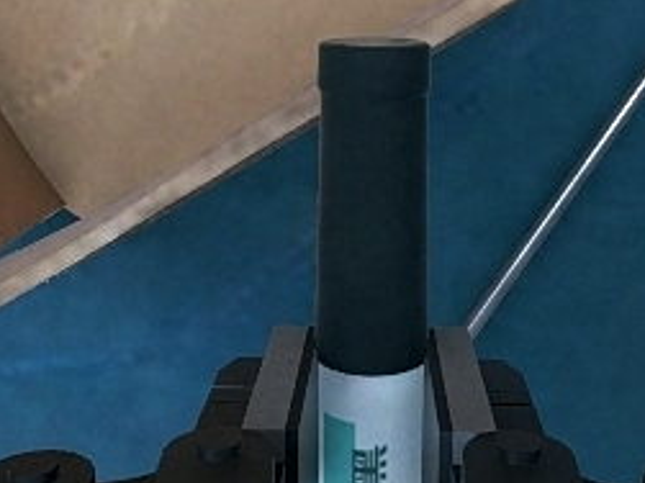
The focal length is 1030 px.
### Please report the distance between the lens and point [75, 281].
Relative to the camera, point [75, 281] sits at a depth of 32.1 centimetres.

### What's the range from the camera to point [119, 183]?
Relative to the camera, point [119, 183] sits at a depth of 30.6 centimetres.

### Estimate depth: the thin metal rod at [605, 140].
From the lens, the thin metal rod at [605, 140] is about 28.8 centimetres away.

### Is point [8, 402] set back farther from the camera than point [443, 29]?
Yes

